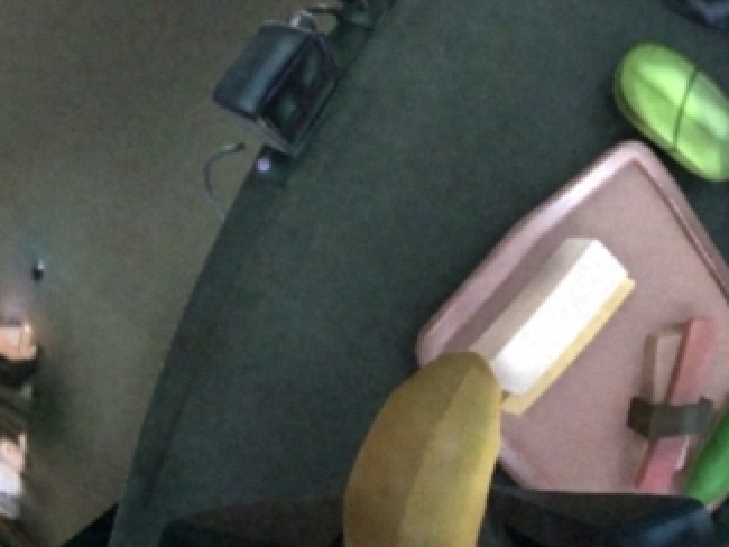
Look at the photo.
The depth of point (505,292) is 0.170 m.
From where the picture was taken, the white block at (537,348) is about 0.141 m away.
The distance from the green toy vegetable at (687,115) to the yellow banana at (411,438) is 0.197 m.
Depth-wise, point (570,440) exceeds the yellow banana at (411,438) by 0.083 m.
In this image, the depth of the green toy vegetable at (687,115) is roughly 0.150 m.
Between point (638,375) and point (523,323), the one lying at greater depth is point (638,375).
